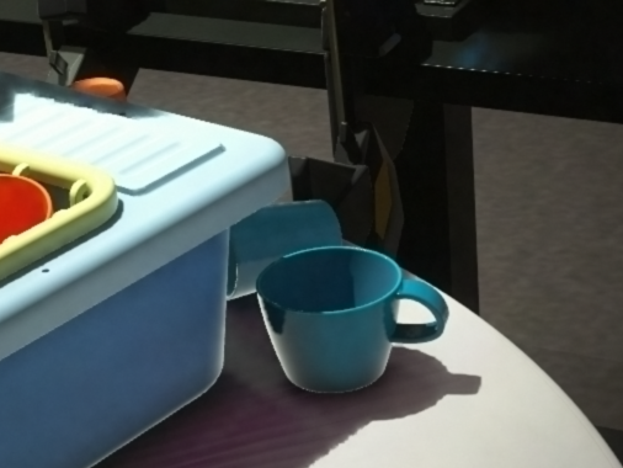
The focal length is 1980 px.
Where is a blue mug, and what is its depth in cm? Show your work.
Location: (353, 323)
Edges: (271, 339), (430, 286)
Size in the image = sqrt((430 - 271)^2 + (339 - 286)^2) = 168 px
Actual size: about 6.6 cm
Distance from the camera = focal length * actual size / size in the image = 1980 * 6.6 / 168 = 77.8 cm
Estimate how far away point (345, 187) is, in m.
1.21
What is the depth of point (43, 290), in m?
0.68
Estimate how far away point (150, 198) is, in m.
0.74
